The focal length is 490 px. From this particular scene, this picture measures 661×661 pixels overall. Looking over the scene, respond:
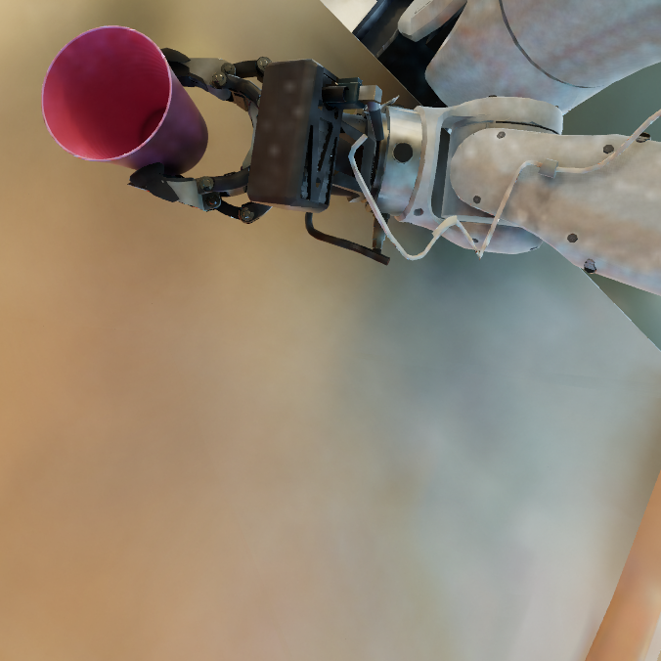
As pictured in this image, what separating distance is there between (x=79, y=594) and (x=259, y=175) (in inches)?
19.95

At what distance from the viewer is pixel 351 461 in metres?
0.644

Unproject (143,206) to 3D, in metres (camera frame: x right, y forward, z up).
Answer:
(-0.207, 0.527, 0.145)

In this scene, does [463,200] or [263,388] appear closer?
[463,200]

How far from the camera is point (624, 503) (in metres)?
0.830

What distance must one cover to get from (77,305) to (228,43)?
351 mm

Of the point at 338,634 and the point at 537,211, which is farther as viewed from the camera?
the point at 338,634

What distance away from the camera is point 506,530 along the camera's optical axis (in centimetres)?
74.2

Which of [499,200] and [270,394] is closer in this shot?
[499,200]

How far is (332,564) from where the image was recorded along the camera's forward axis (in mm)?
645

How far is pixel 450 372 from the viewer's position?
692 mm

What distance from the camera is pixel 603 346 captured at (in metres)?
0.800

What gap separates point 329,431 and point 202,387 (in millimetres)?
165

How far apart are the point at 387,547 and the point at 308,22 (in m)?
0.681

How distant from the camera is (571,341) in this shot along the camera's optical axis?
773 mm

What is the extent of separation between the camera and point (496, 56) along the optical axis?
52.0cm

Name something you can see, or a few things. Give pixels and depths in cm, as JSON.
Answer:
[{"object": "purple plastic cup", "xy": [117, 105], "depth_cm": 30.7}]

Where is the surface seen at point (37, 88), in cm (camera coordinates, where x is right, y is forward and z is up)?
(-30.7, 47.7, 25.9)
